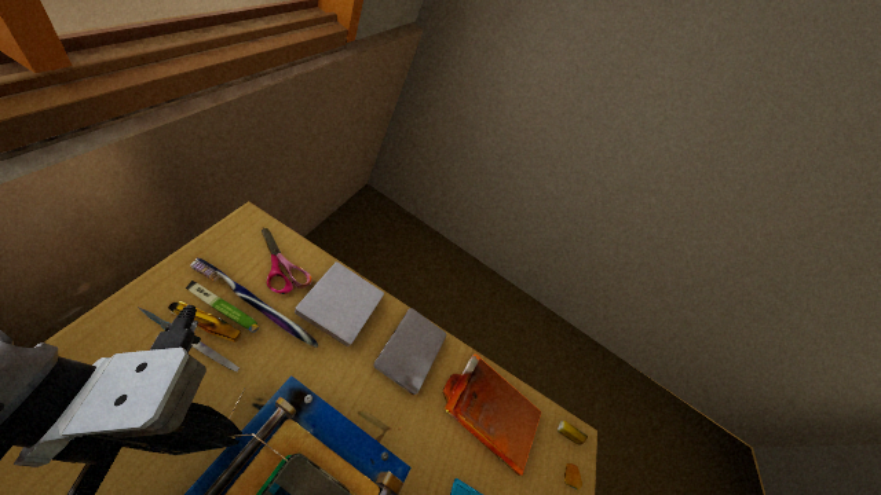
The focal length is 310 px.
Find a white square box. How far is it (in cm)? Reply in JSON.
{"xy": [325, 307], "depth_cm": 44.8}
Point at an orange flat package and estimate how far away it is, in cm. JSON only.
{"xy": [499, 409], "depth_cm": 48.6}
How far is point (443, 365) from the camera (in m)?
0.504
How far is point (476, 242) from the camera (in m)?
1.644
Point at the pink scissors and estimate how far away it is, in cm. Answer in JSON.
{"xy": [277, 270], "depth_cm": 45.8}
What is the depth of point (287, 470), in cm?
26.5
